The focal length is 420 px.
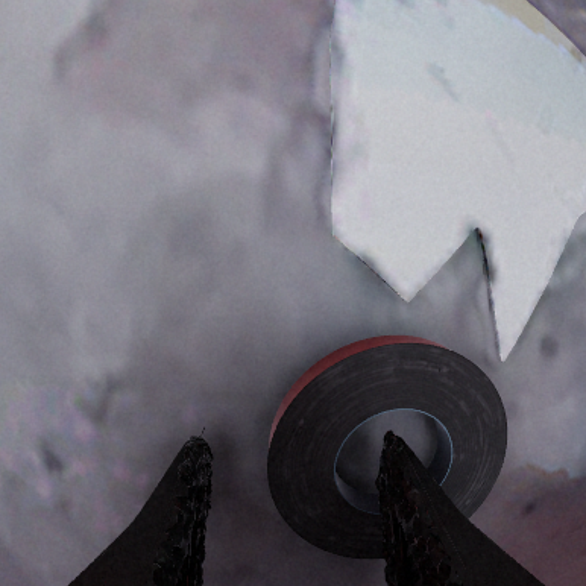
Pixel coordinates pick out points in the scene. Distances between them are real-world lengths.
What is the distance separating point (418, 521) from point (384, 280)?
66 mm

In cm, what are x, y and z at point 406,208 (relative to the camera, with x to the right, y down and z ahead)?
(3.3, -2.4, 11.5)

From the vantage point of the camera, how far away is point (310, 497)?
0.111 metres

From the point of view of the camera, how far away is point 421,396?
109 millimetres

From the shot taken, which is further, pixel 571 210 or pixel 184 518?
pixel 571 210

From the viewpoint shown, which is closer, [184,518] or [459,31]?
[184,518]

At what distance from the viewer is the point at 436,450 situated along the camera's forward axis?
0.123 meters

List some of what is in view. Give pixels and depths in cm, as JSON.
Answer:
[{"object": "tape roll", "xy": [310, 421], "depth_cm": 10.9}, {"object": "white paper scrap", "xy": [472, 131], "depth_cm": 11.3}]

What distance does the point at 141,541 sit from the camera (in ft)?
0.213

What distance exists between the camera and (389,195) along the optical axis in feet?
0.375

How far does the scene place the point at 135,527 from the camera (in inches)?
2.69

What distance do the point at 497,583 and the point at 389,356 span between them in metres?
0.065

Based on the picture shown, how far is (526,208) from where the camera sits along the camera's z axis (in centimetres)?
11.6

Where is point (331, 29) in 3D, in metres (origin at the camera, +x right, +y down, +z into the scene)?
(0.013, -0.081, 0.110)

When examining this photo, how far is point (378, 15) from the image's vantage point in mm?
110

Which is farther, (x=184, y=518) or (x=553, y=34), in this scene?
(x=553, y=34)

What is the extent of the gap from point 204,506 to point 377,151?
0.109 meters

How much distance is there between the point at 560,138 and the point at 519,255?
45 mm
